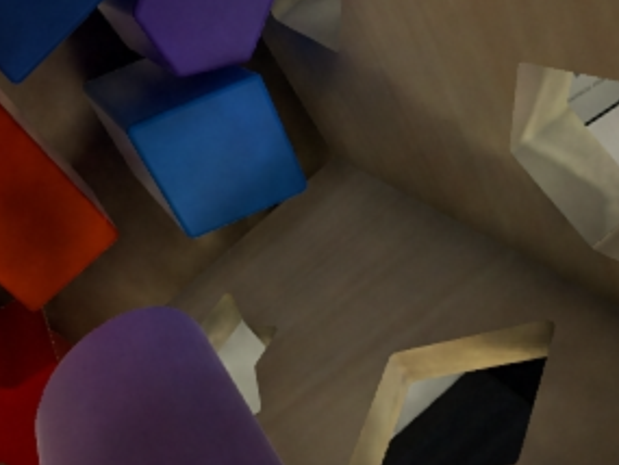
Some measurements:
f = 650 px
Work out which of the spot at pixel (253, 403) and the purple hexagon block near (192, 5) is closer to the camera.
Answer: the purple hexagon block near (192, 5)
Work out which of the spot at pixel (231, 440) and the spot at pixel (485, 18) is closer to the camera.
Answer: the spot at pixel (231, 440)
Work out which of the spot at pixel (216, 144) and the spot at pixel (205, 390) is closer to the camera.
Answer: the spot at pixel (205, 390)
Work out which of the spot at pixel (11, 74) and the spot at pixel (489, 231) is closer to the camera.
Answer: the spot at pixel (11, 74)
Judging from the image, how far is the purple hexagon block near (192, 5) from the spot at pixel (11, 74)?
Answer: 3.2 centimetres
What is the true 3D distance from the spot at pixel (489, 231) to the spot at pixel (485, 18)?
Answer: 5.3 centimetres
how far is it the spot at pixel (253, 403) to the spot at pixel (231, 440)
Answer: 15.3 centimetres
